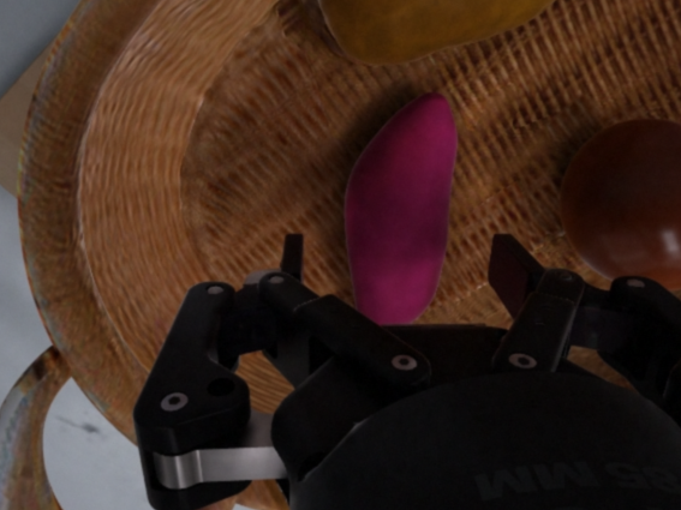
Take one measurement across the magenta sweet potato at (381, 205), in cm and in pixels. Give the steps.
True span ~ 4.4 cm
Edge pixels: (344, 202), (448, 212)
Apparent span = sqrt((448 - 344)**2 + (212 - 202)**2) = 104 px
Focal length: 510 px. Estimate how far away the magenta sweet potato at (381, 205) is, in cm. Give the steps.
Depth = focal length * true span / apparent span = 510 * 4.4 / 104 = 21.6 cm
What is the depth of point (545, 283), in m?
0.153
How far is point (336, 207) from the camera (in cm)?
24.0
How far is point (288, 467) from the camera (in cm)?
9.9
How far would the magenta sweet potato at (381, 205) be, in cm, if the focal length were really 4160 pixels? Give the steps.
Depth = focal length * true span / apparent span = 4160 * 4.4 / 104 = 176.0 cm
